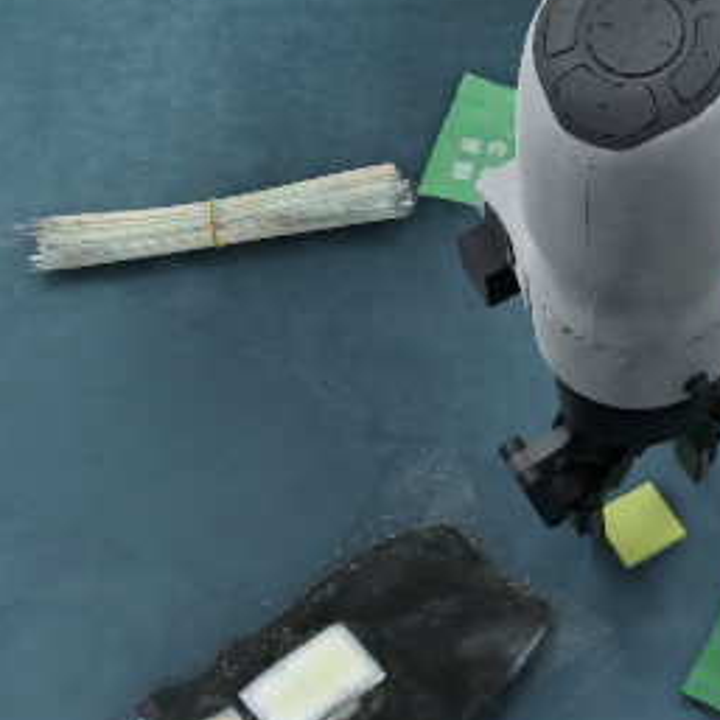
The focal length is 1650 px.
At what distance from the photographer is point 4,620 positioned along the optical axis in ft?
2.865

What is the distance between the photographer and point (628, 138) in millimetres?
535

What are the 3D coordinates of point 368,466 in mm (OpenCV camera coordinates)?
(5, 57, 888)

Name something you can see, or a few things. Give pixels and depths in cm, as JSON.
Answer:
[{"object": "black bag", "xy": [317, 696], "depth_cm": 79.1}]

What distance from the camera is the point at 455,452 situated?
0.885 metres

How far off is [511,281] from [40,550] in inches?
12.48

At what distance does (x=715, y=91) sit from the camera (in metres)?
0.530

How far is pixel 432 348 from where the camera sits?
0.922m

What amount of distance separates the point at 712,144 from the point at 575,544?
0.350 meters

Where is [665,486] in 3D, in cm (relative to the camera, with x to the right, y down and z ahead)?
(16.0, 6.6, 85.6)

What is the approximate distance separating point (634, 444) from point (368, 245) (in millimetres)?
300

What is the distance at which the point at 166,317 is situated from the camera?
3.144 ft

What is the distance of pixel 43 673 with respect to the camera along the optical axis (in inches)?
33.61

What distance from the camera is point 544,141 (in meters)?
0.552
